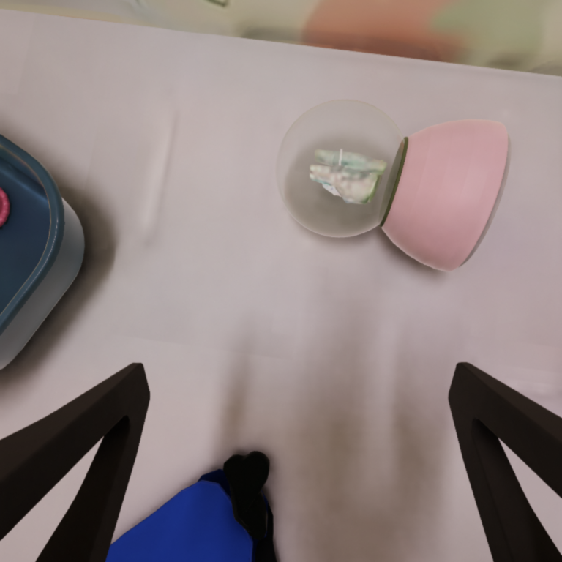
**Question:** How far left/right must the TCP travel to sit in line with the snow globe near (424, 216)? Use m.
**Answer:** Should be 0.064 metres to the right.

**Question:** Say the move that gets the fingers lined up with the spot at pixel (478, 181). Use m.
**Answer:** Translate 0.084 metres to the right and 0.031 metres up.

**Question:** how much to nudge the hand left or right for the spot at pixel (435, 160)
Use m.
**Answer:** Roughly 0.067 metres to the right.

**Question:** Project the fingertip-to-snow globe near (424, 216) vector onto the approach axis: how long is it? Use m.
**Answer:** Close to 0.103 metres.

**Question:** how much do i slide the jaws over and up or down so they're lined up on the spot at pixel (209, 522)
Use m.
**Answer:** You'd go 0.045 metres to the left and 0.145 metres down.

